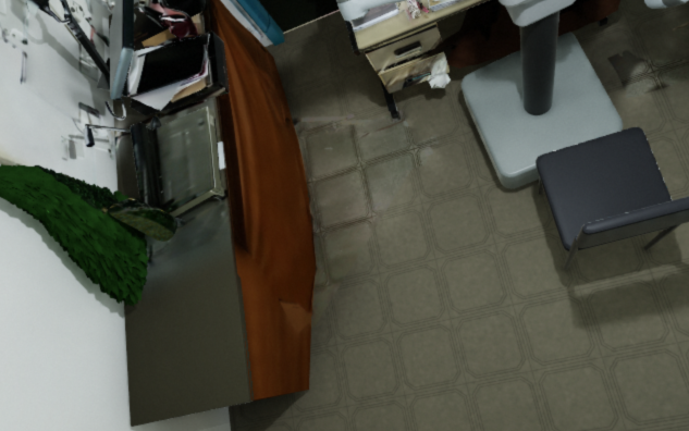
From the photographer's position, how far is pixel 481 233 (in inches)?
98.24

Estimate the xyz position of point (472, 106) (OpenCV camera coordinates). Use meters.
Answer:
(0.624, -0.531, 2.393)

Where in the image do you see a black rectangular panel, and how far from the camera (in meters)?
[181,66], 2.278 meters

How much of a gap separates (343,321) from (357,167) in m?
0.867

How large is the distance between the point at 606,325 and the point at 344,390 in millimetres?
1302

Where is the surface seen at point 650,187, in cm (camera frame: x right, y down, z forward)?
(116.0, -10.6, 183.6)

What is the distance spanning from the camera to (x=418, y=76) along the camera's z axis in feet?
7.890

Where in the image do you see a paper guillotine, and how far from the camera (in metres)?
[180, 174], 2.163 metres

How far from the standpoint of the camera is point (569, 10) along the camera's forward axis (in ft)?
6.953

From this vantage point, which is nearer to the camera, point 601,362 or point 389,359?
point 601,362

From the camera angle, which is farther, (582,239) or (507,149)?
(507,149)

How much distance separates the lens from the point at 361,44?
84.98 inches

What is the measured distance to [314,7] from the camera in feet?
10.533

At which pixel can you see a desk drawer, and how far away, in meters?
[407,42], 2.190 meters

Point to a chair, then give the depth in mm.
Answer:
(619,175), 1884 mm

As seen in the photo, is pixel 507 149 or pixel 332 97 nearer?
pixel 507 149

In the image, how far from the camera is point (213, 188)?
6.868 feet

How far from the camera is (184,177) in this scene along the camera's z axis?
7.054 feet

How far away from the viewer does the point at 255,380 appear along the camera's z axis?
2.012 metres

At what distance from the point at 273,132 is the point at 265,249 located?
0.740 metres

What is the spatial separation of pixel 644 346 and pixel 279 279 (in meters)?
1.685

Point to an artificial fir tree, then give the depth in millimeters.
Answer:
[113, 250], 2039 millimeters
